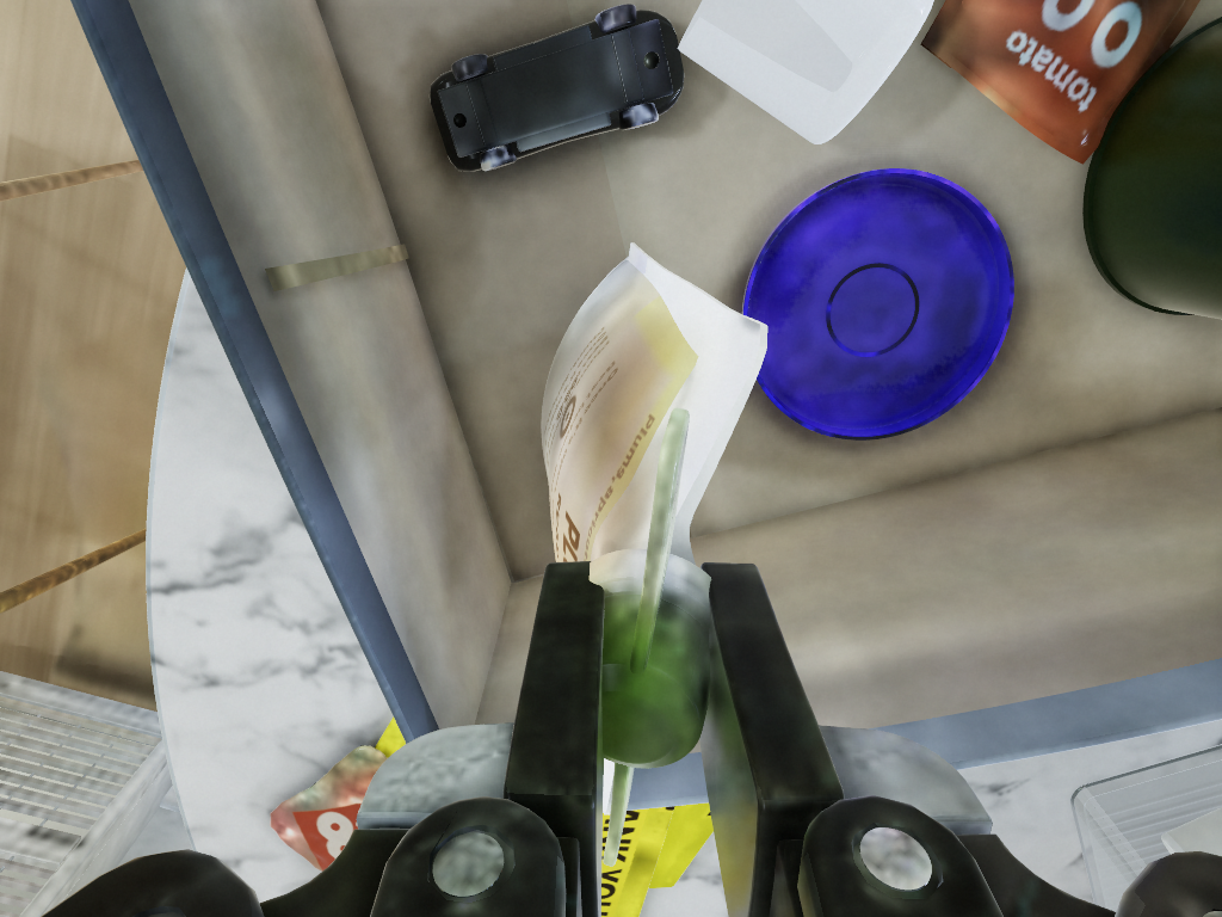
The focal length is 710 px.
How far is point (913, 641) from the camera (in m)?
0.19
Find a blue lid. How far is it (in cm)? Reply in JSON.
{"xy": [887, 336], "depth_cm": 23.7}
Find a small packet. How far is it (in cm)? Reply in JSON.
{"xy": [618, 382], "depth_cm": 11.2}
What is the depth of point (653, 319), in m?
0.12
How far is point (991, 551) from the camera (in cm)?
21.4
